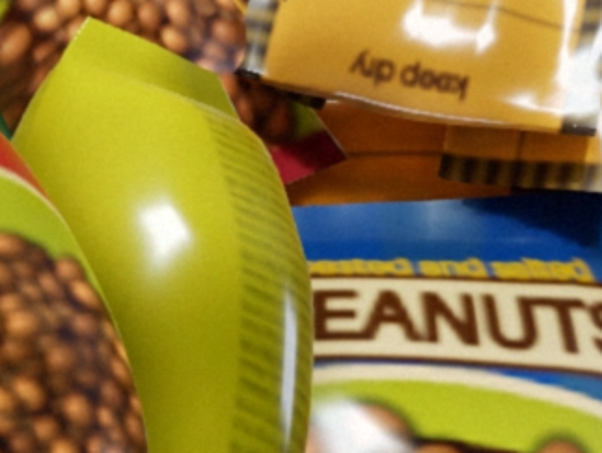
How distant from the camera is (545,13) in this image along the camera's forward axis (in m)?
0.598

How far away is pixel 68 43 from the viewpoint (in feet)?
1.905

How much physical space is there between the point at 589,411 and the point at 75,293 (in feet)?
0.275

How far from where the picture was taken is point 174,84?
1.879 ft

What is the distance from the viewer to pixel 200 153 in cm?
55.7

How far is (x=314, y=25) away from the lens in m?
0.596

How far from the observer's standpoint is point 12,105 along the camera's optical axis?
1.923 feet

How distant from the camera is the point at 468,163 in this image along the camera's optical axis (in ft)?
1.977

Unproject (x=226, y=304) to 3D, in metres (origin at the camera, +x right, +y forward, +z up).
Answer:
(-0.009, 0.549, -0.010)

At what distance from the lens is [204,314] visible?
1.796ft

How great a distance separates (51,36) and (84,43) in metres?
0.014

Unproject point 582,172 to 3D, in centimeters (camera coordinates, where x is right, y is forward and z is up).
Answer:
(3.9, 60.0, 0.8)

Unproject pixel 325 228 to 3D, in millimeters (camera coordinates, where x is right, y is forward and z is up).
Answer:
(3, 598, 0)

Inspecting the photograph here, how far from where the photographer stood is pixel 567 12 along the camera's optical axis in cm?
59.9
